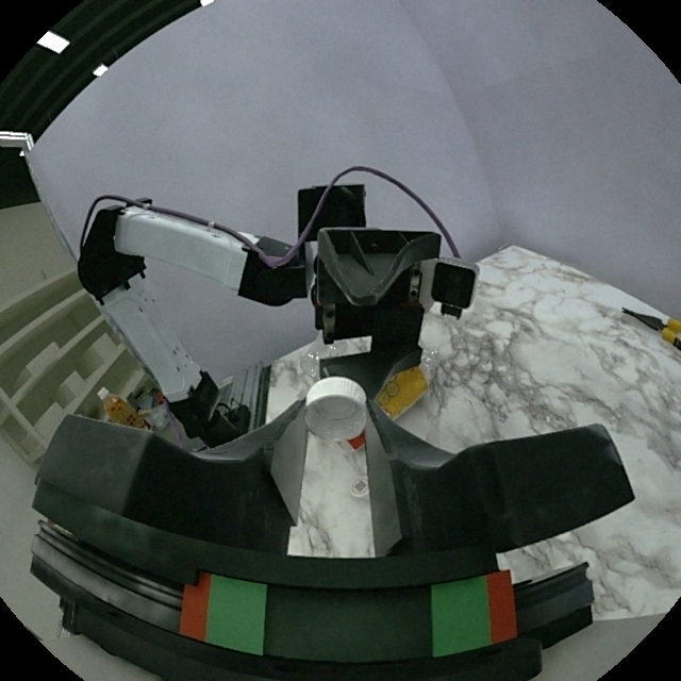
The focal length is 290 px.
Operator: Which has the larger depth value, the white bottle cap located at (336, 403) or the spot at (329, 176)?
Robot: the spot at (329, 176)
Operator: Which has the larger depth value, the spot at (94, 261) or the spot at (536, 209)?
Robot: the spot at (536, 209)
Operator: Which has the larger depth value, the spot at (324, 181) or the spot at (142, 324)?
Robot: the spot at (324, 181)
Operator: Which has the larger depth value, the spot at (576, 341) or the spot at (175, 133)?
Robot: the spot at (175, 133)
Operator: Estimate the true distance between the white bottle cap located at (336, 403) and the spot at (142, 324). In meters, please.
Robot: 0.339m
